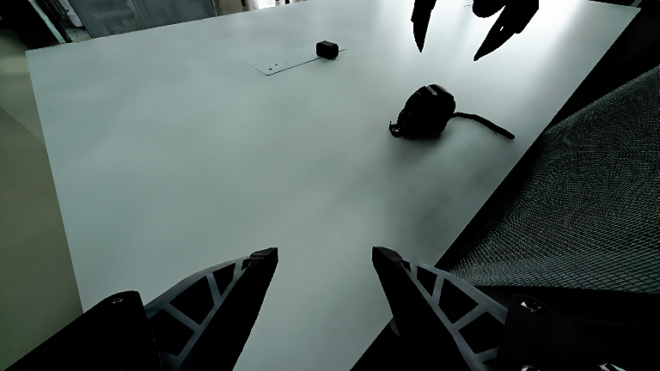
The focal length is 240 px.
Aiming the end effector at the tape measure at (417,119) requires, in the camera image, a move up.
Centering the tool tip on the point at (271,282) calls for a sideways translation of 62 millimeters to the left.
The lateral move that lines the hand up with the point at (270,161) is 97 millimeters to the left.
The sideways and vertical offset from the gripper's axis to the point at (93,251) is 286 millimeters to the left and 70 millimeters down.
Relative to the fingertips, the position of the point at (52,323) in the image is lower.
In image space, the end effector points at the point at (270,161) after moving up.
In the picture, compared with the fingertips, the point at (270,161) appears higher.
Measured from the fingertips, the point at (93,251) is 335 millimeters away.
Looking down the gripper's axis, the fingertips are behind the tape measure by 324 millimeters.
